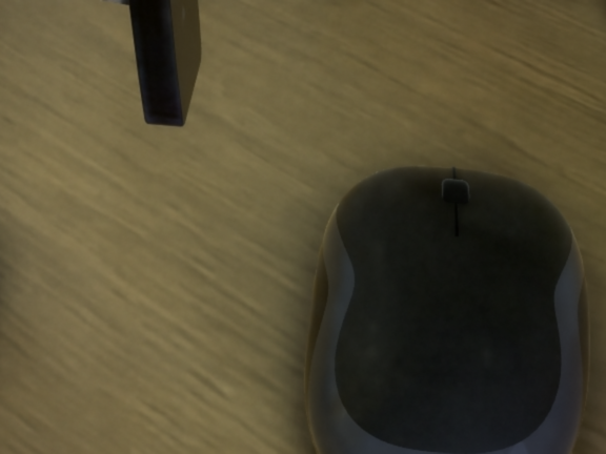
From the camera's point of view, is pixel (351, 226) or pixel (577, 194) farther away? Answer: pixel (577, 194)
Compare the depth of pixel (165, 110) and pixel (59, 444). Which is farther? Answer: pixel (59, 444)
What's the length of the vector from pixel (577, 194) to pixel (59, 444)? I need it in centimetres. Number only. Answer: 14.4
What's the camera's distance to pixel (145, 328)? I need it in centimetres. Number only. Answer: 30.7
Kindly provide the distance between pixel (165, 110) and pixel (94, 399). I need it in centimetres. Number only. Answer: 8.7
